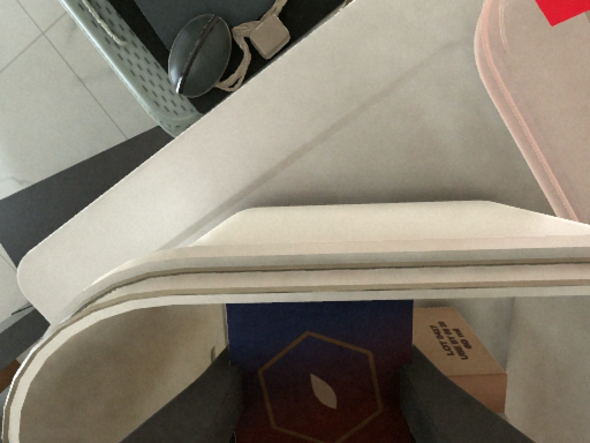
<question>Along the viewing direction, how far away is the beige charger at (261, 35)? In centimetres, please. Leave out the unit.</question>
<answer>43.4</answer>
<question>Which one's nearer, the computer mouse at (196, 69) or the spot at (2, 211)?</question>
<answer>computer mouse at (196, 69)</answer>
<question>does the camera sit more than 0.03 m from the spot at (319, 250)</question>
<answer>Yes</answer>
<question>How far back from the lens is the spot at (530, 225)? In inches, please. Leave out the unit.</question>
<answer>4.5</answer>
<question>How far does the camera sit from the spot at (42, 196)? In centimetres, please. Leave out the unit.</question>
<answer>99.5</answer>
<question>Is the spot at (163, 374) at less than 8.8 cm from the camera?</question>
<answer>No</answer>
